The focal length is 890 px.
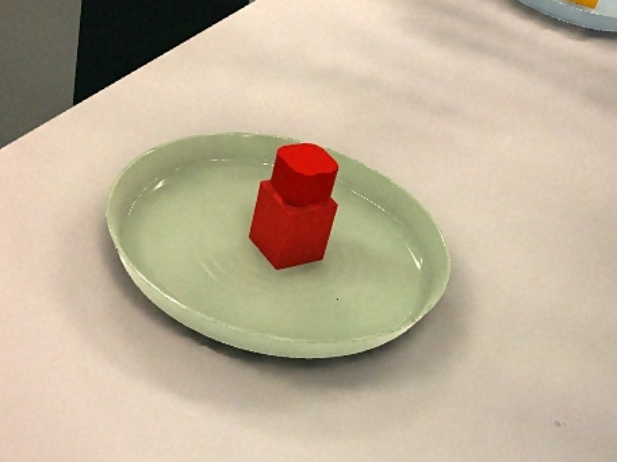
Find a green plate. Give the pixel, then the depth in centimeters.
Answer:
(169, 222), 47.8 centimeters

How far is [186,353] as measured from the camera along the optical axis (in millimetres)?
410

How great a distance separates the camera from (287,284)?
45.6 cm

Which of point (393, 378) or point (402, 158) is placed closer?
point (393, 378)

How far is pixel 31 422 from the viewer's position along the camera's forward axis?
362 mm

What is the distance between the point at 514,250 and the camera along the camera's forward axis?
540 millimetres

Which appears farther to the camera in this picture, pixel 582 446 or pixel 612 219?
pixel 612 219

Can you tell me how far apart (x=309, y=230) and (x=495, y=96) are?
32.5cm

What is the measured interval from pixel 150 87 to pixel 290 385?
275 millimetres

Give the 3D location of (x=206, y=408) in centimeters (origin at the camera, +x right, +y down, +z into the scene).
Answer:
(-4.4, 7.7, 38.6)

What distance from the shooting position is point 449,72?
739 millimetres

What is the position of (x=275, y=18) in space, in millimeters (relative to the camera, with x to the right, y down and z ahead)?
(-27, -177, 746)

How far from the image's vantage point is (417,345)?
44.8 centimetres

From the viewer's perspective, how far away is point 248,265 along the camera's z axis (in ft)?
1.516

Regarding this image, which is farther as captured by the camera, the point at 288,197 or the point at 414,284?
the point at 414,284

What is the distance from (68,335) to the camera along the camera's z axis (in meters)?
0.405

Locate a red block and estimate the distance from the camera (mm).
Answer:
(296, 181), 437 mm

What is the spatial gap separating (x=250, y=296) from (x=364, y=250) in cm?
8.2

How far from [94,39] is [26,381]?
0.747m
